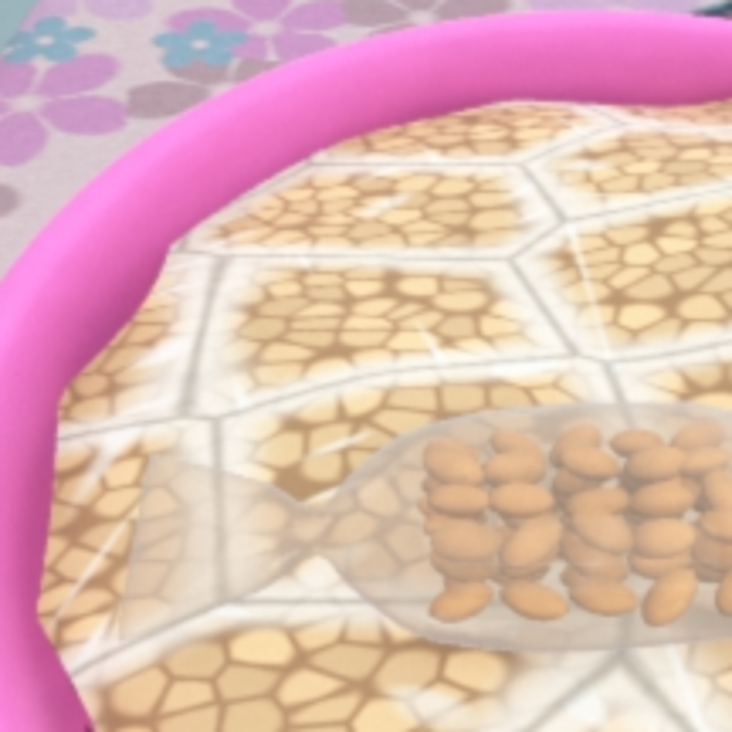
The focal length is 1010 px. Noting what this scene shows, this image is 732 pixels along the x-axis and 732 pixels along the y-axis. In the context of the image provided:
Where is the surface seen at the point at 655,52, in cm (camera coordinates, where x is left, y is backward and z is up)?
(-10.3, -35.4, 11.1)

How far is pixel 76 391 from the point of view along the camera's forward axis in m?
0.27

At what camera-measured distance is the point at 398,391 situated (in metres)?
0.24

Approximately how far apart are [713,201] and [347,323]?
111 mm

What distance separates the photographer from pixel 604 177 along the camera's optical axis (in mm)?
303

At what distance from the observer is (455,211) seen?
0.30 meters

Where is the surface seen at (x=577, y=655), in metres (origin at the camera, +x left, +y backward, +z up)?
(-0.042, -0.194, -0.058)

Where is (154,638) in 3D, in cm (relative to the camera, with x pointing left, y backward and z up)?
(4.4, -21.7, -5.7)

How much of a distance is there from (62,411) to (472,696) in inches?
5.30

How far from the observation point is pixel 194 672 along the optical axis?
0.689 ft

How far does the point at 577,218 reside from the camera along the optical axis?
0.29 meters

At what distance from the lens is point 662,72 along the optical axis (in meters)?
0.36

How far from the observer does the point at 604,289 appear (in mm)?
267

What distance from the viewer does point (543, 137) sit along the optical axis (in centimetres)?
33.0
